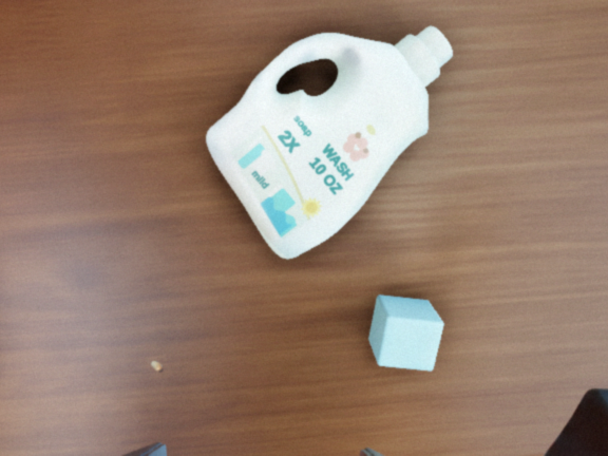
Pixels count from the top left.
the white detergent bottle at 319,148 vs the blue cube at 401,326 closest:
the white detergent bottle
which farther the spot at 259,67 vs the spot at 548,289:
the spot at 548,289
range the white detergent bottle at 319,148 to the blue cube at 401,326:
8.3 centimeters
estimated 3D distance, the spot at 201,153 to the spot at 131,287:
6.8 centimeters
depth to the spot at 12,11:
19.6 centimeters
